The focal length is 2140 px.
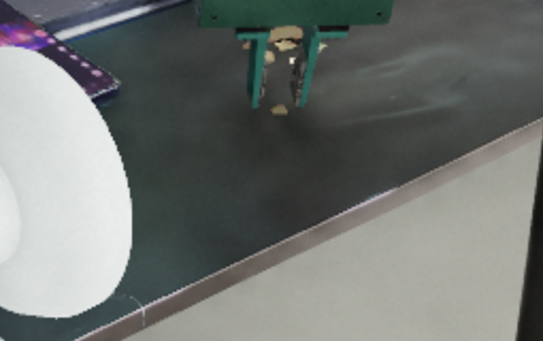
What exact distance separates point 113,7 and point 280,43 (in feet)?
0.48

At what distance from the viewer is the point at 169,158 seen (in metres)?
1.63

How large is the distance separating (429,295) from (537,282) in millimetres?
1544

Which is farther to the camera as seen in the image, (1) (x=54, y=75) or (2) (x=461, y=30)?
(2) (x=461, y=30)

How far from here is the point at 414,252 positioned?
3.13 m

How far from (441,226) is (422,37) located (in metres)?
1.35

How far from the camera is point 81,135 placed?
1.20 metres

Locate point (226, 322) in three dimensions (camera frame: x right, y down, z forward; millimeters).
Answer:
(-61, 208, 2913)

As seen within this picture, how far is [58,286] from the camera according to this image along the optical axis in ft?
4.04

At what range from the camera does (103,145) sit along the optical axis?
47.35 inches

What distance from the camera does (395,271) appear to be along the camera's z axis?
307.6 centimetres

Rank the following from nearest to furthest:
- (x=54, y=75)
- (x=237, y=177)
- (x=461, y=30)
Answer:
1. (x=54, y=75)
2. (x=237, y=177)
3. (x=461, y=30)

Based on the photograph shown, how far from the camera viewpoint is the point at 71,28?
182.1 centimetres

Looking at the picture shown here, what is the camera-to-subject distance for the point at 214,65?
5.907ft

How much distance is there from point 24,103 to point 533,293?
443 millimetres

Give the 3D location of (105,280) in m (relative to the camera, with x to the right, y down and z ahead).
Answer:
(-0.096, 0.063, 1.229)

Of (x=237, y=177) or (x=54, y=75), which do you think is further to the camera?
(x=237, y=177)

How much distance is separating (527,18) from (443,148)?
0.30 metres

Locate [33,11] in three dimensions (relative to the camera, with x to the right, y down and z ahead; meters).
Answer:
(-0.203, -0.135, 1.814)

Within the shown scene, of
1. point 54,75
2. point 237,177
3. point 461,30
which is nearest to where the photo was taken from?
point 54,75

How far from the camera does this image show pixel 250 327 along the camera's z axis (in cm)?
290.6

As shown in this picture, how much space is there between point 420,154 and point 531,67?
0.22 m
